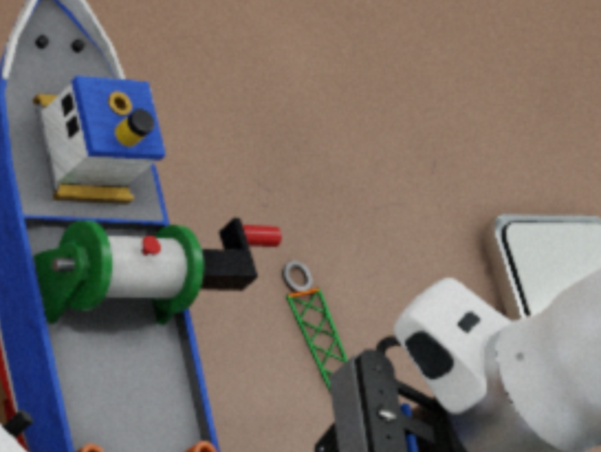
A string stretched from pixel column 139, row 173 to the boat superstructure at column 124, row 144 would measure 0.04 m.
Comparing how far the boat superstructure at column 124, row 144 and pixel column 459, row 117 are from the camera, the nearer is the boat superstructure at column 124, row 144.
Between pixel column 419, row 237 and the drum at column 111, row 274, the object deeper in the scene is pixel column 419, row 237.
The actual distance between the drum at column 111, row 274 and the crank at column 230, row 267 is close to 0.10 m.
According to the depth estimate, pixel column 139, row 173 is 1.49 m from the camera.
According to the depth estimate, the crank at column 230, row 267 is 1.49 m from the camera.
